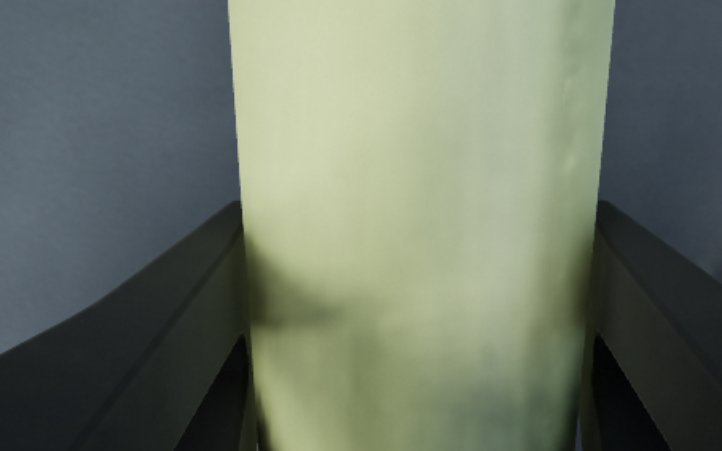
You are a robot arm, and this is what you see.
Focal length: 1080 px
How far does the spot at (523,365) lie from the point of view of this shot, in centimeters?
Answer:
9.4 centimeters
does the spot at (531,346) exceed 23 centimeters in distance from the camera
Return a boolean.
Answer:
false
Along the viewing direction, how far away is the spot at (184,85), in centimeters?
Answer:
16.3 centimeters
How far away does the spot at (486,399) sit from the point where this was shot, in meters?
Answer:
0.094 meters
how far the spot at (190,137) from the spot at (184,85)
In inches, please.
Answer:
0.3 inches
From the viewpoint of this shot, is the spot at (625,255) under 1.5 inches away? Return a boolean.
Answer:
false
